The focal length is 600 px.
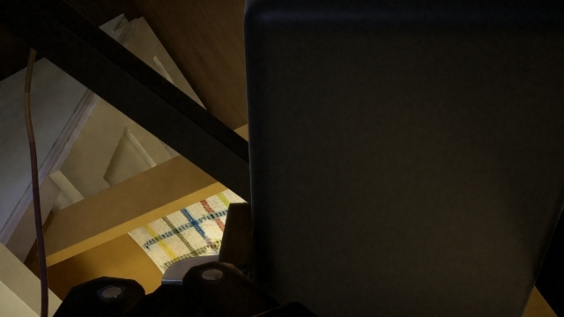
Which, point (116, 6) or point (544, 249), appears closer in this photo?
point (544, 249)

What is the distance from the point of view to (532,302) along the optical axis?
191.3 cm

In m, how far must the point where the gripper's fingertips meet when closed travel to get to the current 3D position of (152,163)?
0.911

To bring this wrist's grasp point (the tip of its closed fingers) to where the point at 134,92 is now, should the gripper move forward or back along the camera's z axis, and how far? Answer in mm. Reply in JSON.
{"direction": "forward", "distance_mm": 111}

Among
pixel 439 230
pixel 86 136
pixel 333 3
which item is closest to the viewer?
pixel 333 3

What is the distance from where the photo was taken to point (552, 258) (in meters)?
0.147

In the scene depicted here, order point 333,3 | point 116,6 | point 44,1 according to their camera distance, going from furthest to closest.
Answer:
1. point 116,6
2. point 44,1
3. point 333,3

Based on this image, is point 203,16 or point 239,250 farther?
point 203,16

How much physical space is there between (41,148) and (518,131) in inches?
33.84

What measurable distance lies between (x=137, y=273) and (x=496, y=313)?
723mm

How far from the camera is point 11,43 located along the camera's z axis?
4.682 ft

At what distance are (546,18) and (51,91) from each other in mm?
1139

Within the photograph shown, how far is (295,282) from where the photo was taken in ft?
0.502

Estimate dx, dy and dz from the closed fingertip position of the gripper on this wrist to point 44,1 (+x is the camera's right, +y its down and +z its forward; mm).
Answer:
(-135, -87, 93)

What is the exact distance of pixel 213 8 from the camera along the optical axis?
4.522 ft

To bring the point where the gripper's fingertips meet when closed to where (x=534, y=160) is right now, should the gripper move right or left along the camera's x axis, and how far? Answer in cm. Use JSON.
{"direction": "right", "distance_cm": 2.5}

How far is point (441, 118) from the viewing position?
0.123 metres

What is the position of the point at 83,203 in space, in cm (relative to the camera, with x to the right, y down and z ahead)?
(-25.4, 5.8, 76.0)

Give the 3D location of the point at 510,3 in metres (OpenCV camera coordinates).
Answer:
(0.043, -0.029, 0.112)

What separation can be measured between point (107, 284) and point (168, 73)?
3.930ft

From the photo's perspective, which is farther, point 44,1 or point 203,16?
point 203,16

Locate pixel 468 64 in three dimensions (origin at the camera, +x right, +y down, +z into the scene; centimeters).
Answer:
(3.6, -1.8, 11.6)

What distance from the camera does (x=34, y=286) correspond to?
637 millimetres

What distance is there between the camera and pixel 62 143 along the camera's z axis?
0.860 m

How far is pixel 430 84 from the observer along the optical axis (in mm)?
118

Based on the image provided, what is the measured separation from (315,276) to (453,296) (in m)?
0.038

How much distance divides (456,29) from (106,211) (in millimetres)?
651
